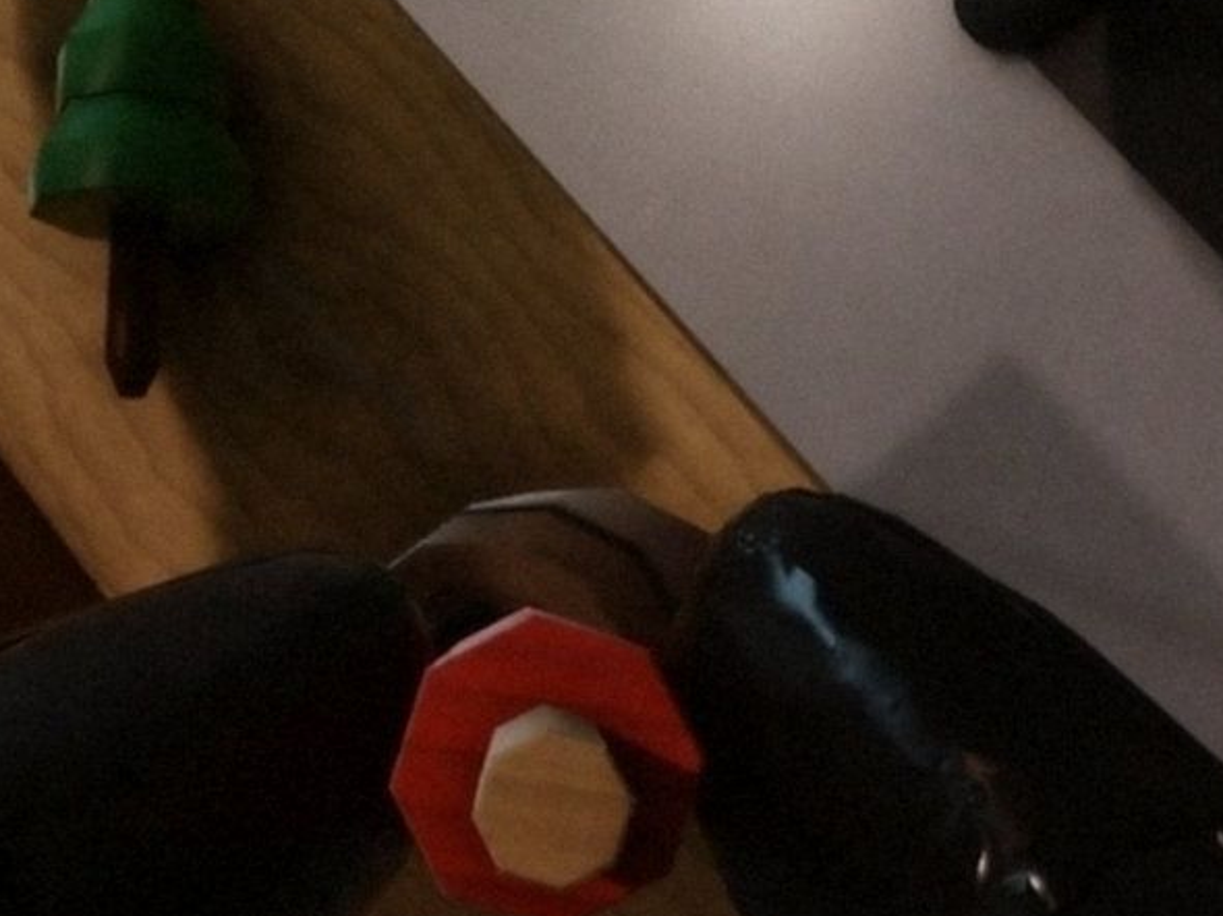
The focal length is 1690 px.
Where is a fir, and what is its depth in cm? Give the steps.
Position in the image: (141, 15)
Edge pixels: (52, 129), (250, 180)
Span in the image = sqrt((250 - 52)**2 + (180 - 129)**2) = 204 px
True span ~ 2.7 cm
Depth = focal length * true span / span in the image = 1690 * 2.7 / 204 = 22.4 cm
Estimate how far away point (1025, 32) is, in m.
0.915
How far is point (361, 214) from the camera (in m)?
0.237
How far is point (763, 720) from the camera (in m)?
0.085
